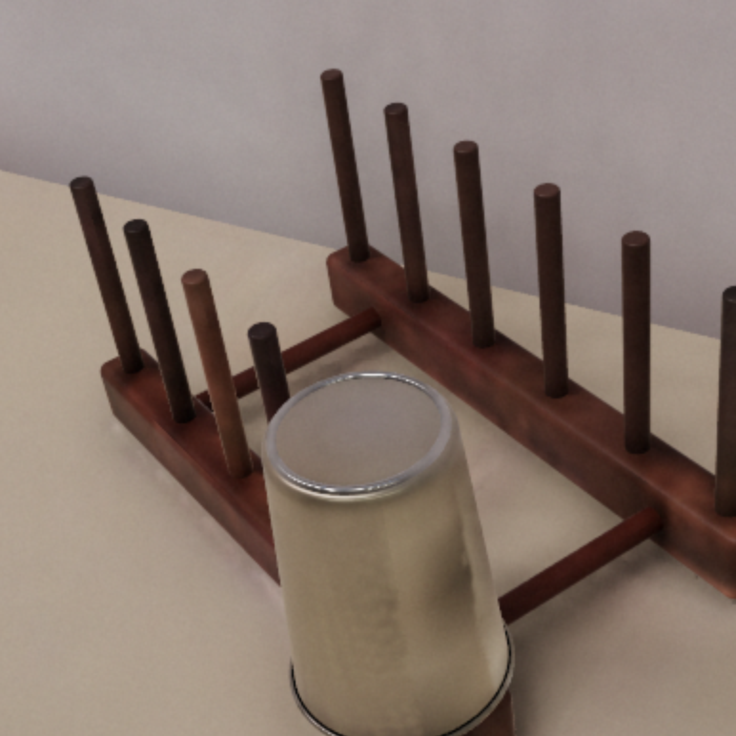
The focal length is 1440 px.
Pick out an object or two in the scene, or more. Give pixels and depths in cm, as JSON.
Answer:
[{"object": "dark red wooden rack", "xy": [653, 477], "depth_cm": 43.1}, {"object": "silver metal cup", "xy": [361, 443], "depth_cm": 33.2}]

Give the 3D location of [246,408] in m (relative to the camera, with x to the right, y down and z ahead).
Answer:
(-0.044, 0.015, 0.526)

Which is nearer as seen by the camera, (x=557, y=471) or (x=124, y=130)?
(x=557, y=471)

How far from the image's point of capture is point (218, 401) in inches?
17.16

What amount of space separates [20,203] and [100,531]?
0.24 meters

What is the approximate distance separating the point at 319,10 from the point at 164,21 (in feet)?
0.27

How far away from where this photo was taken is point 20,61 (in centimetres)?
66.3

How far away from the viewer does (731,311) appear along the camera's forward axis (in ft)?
1.22

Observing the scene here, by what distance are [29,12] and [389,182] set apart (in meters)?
0.19

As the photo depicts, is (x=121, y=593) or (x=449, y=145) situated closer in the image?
(x=121, y=593)

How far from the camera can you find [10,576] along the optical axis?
0.47 m

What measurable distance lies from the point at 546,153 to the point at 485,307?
0.08 metres

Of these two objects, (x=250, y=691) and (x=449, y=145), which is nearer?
(x=250, y=691)

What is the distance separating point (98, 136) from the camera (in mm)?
663

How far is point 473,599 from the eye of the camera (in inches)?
13.74

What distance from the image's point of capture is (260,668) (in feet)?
1.39

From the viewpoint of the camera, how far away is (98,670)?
43.1 centimetres

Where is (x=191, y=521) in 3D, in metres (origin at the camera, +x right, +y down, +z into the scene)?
(-0.059, 0.051, 0.480)
